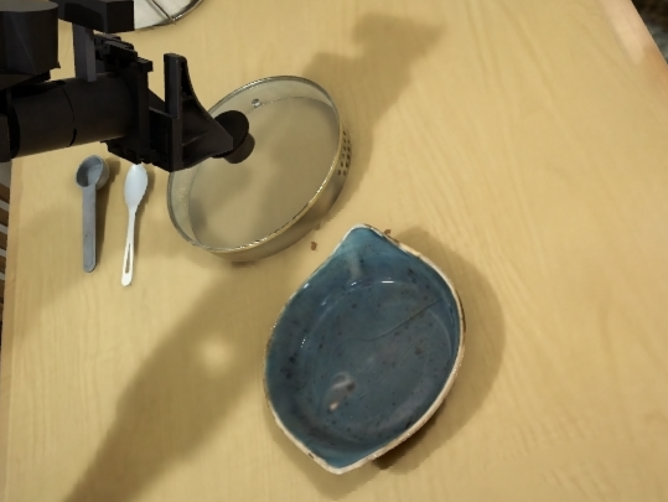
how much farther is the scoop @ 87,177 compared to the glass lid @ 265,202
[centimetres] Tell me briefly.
21.6 cm more distance.

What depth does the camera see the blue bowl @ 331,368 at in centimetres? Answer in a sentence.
It's about 78.3 cm away.

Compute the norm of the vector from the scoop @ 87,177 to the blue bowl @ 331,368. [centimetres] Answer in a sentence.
My estimate is 45.4 cm.

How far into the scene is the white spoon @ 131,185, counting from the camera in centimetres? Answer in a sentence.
It's about 103.5 cm away.

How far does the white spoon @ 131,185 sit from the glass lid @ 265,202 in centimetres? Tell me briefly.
Around 23.9 cm, point to point.

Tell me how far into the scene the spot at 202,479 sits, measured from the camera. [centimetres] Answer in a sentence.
I'd estimate 80.7 cm.

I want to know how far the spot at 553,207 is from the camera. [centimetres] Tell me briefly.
Somewhere near 75.9 cm.

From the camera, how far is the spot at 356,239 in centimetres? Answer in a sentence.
I'd estimate 79.2 cm.

